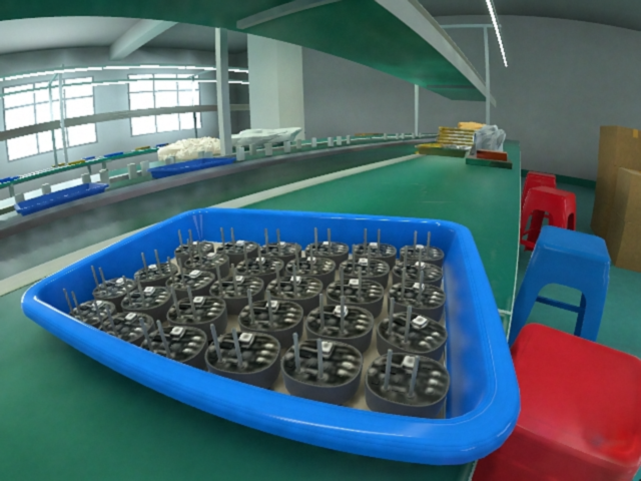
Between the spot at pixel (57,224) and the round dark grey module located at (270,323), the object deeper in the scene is the spot at pixel (57,224).
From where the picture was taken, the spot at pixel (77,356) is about 12.0 centimetres away.
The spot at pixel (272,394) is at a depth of 7.5 centimetres.
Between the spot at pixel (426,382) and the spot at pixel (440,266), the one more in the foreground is the spot at pixel (426,382).
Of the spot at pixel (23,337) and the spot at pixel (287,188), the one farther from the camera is the spot at pixel (287,188).
